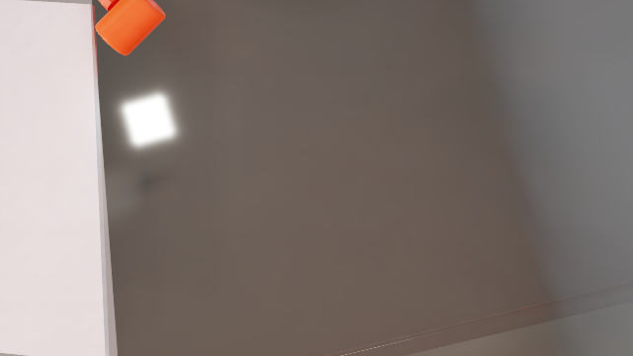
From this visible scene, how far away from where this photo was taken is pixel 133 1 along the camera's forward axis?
144 mm

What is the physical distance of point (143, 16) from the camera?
5.68 inches

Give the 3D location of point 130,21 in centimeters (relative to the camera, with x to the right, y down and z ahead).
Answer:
(-3.9, -3.3, 14.4)

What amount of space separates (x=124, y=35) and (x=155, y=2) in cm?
1.2

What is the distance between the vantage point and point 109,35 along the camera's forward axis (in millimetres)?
145

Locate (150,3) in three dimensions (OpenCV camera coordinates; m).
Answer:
(-0.035, -0.037, 0.144)

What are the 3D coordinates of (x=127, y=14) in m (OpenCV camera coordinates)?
(-0.040, -0.034, 0.144)

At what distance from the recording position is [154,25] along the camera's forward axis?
14.8 centimetres

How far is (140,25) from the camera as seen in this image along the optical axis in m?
0.145

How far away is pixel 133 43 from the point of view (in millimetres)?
148

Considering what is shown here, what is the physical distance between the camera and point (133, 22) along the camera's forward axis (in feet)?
0.474

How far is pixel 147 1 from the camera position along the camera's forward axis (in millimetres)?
144

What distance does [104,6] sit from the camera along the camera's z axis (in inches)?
5.87
